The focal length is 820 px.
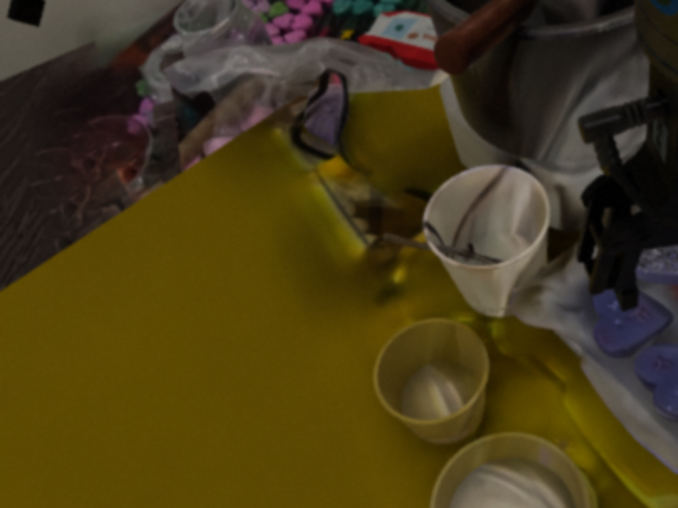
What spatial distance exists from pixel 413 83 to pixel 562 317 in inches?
32.36

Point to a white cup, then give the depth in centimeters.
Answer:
[503,209], 44.3 centimeters

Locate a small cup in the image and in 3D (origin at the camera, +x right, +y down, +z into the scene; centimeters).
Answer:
(429,367), at (4.7, 5.9, 42.5)

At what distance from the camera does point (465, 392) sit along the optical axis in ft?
1.347

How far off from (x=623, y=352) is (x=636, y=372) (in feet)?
0.044

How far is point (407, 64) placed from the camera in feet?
3.989

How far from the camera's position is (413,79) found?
46.50 inches

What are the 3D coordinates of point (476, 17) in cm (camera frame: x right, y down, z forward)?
(5.6, -9.5, 32.9)

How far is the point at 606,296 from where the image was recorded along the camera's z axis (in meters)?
0.404

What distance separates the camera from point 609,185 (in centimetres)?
28.4

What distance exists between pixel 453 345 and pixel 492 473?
0.068 meters

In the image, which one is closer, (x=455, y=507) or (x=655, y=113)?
(x=655, y=113)

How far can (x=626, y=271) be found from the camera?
0.307 metres

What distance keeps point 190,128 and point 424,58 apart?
36.0 centimetres

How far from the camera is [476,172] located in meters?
0.427

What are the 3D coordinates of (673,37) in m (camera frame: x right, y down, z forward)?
(0.080, -0.052, 0.191)

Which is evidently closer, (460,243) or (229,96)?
(460,243)

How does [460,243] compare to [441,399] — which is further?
[460,243]

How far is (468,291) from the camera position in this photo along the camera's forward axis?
1.390 ft
